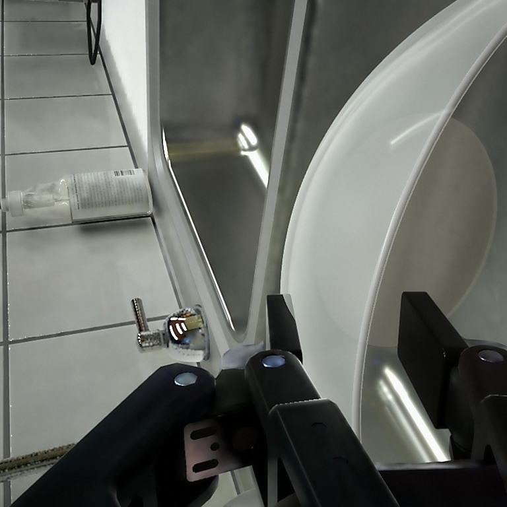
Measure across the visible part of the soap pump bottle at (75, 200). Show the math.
Real size ≈ 6.7 cm
Opposite edges: (73, 174), (77, 222)
Apparent size = sqrt((77 - 73)^2 + (222 - 174)^2) = 48 px
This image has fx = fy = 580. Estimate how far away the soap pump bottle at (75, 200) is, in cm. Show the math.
Depth = focal length * real size / apparent size = 580 * 6.7 / 48 = 81.0 cm
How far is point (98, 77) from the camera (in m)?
1.18
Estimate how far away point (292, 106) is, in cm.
31.6
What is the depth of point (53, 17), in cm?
140.5
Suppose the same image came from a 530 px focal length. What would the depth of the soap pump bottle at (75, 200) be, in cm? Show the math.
Depth = focal length * real size / apparent size = 530 * 6.7 / 48 = 74.0 cm
